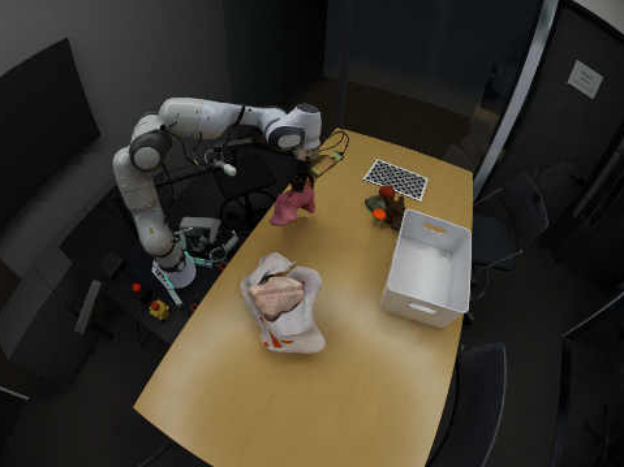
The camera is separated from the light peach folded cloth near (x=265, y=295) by 0.844 m.
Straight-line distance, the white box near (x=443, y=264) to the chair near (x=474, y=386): 0.516 m.
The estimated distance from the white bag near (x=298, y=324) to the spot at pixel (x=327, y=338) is 0.191 m.
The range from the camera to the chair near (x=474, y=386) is 0.743 m.
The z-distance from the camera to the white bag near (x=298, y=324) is 0.743 m.
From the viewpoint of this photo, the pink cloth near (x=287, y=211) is 1.017 m away.
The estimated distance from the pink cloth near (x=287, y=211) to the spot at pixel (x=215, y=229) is 0.433 m.
